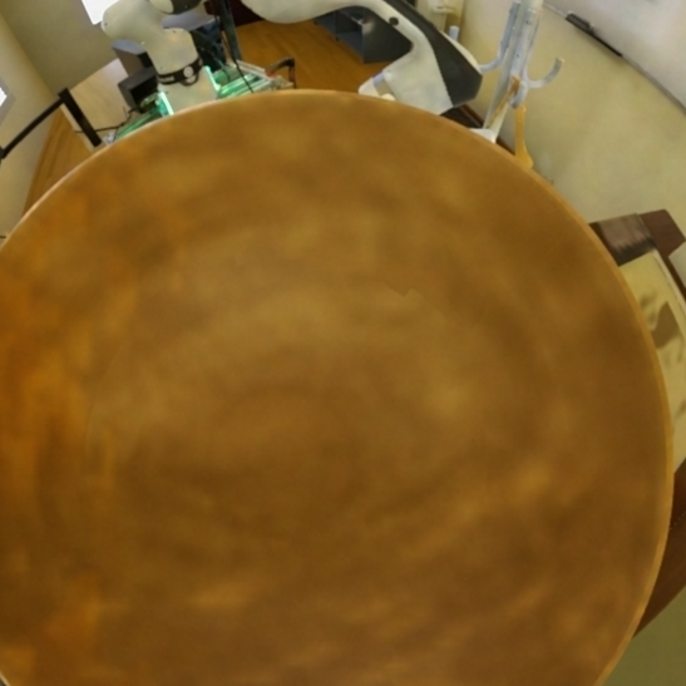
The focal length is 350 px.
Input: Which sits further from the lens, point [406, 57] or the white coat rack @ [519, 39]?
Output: The white coat rack @ [519, 39].
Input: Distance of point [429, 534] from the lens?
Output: Close to 15 cm.
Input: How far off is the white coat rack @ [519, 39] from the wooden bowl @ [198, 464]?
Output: Estimated: 81 cm.
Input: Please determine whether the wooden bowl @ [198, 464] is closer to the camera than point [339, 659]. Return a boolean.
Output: False
